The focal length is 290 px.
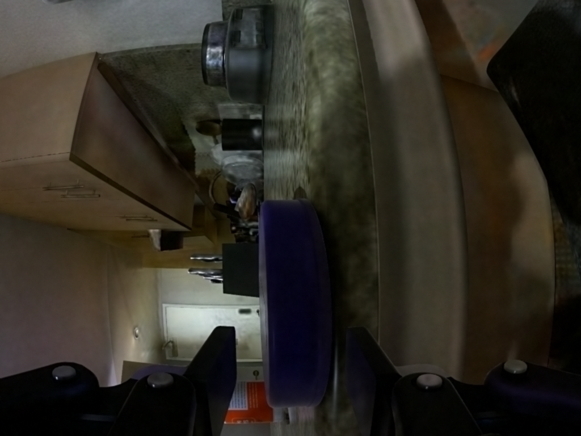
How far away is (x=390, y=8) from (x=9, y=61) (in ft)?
3.271

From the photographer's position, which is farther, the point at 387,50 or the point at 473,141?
the point at 473,141

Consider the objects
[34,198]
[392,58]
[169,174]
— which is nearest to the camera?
[392,58]

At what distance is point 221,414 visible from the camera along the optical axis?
0.062m

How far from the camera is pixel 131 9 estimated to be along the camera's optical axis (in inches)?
18.68

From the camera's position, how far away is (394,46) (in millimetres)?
164

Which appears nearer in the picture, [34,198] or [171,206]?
[34,198]

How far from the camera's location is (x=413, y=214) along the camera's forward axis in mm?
148

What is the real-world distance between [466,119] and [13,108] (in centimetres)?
132.2

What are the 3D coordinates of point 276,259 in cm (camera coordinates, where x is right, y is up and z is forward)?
(-0.5, -1.6, 11.0)

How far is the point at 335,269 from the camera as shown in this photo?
123 millimetres

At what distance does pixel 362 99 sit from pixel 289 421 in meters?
0.237

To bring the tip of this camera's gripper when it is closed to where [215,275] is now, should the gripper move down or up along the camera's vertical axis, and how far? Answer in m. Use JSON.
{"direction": "down", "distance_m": 0.100}

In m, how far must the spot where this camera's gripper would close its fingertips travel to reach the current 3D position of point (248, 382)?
0.239

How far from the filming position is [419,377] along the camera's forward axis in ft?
0.144

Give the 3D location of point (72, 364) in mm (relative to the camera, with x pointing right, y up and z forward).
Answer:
(-44, -30, 42)

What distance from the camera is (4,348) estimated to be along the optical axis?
97.4cm

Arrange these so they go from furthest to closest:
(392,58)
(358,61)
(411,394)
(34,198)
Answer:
(34,198) → (392,58) → (358,61) → (411,394)

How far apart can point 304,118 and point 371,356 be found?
0.125 m

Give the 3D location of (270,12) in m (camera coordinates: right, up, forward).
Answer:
(-0.033, 0.341, 0.403)

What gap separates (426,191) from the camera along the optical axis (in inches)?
5.93

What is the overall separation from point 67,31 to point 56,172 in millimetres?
377

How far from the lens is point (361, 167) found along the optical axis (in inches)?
5.06

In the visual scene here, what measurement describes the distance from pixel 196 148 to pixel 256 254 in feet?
2.786

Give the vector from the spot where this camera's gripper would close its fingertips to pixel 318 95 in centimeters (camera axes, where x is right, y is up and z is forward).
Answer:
(1.3, 10.6, 4.9)

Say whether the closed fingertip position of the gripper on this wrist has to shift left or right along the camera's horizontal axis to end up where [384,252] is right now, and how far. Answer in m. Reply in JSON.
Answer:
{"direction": "right", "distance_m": 0.046}

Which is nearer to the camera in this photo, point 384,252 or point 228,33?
point 384,252
